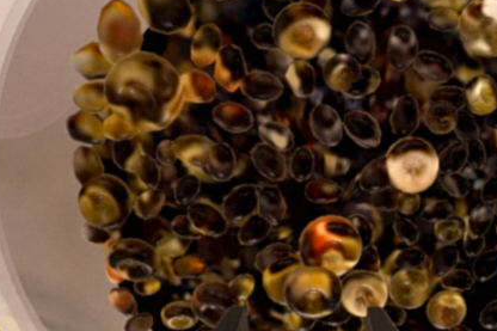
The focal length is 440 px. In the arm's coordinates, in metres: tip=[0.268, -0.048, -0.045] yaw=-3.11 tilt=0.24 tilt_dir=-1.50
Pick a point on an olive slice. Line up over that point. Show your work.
Olive slice: at (330, 252)
Where the gripper would land: (308, 277)
Gap right in the picture ~ 0.005 m
Gap up in the picture ~ 0.005 m
Picture right, in the arm's axes = (cos(yaw), sin(yaw)) = (cos(-3.11), sin(-3.11)) = (-1.000, -0.032)
Picture up, in the arm's axes = (-sin(yaw), cos(yaw)) = (0.032, -1.000)
Move = gap right * picture right + gap up * picture up = 0.005 * (-1.000, -0.032) + 0.005 * (0.032, -1.000) = (-0.005, -0.005) m
New position = tip + move = (0.268, -0.048) + (-0.005, -0.005) = (0.263, -0.053) m
Distance to move = sqrt((-0.005)**2 + (-0.005)**2) = 0.007 m
Lined up before the move (within 0.02 m)? 0.007 < 0.02, so yes
